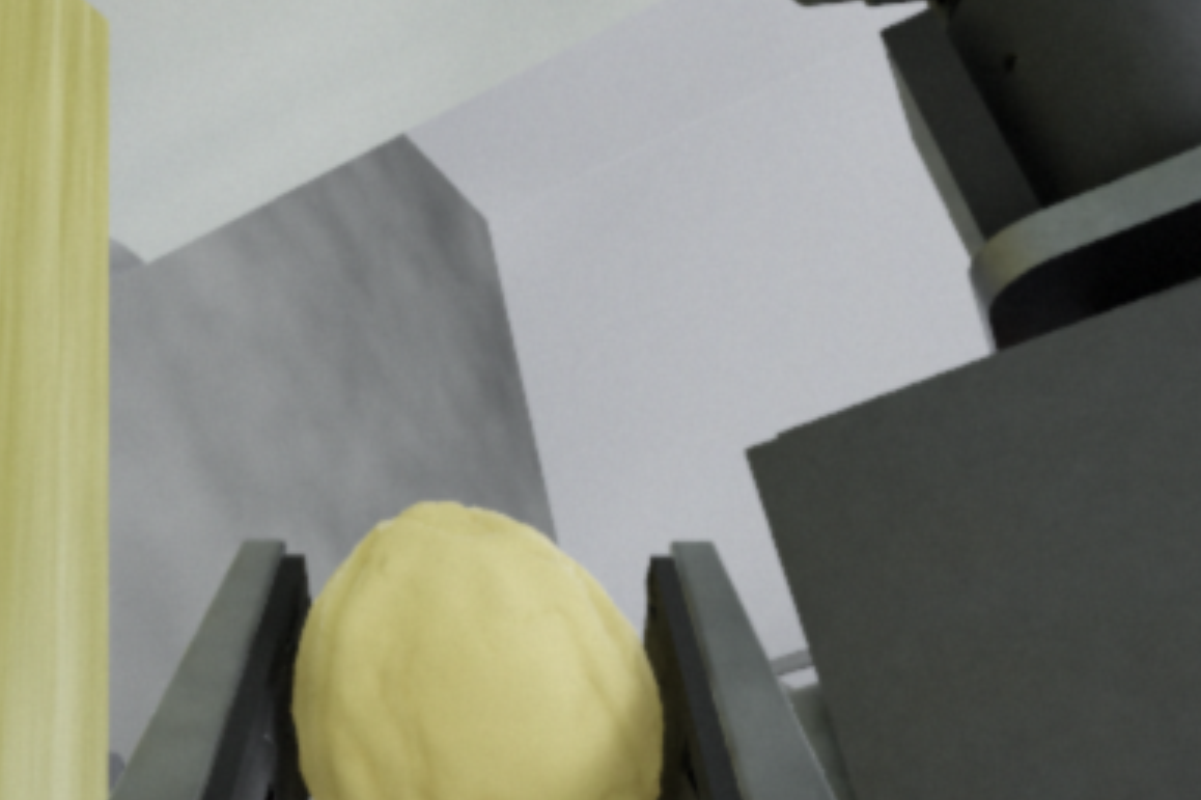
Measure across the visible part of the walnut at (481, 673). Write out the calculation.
True span ~ 2.9 cm
Opposite edges: (296, 673), (652, 673)
Span in the image = 652 - 296 = 356 px
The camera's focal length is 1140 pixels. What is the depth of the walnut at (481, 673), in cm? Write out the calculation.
Distance = focal length * true span / span in the image = 1140 * 2.9 / 356 = 9.3 cm
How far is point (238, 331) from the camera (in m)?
2.02
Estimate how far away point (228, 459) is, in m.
1.84
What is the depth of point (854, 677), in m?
0.29
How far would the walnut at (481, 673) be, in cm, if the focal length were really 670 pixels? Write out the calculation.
Distance = focal length * true span / span in the image = 670 * 2.9 / 356 = 5.5 cm
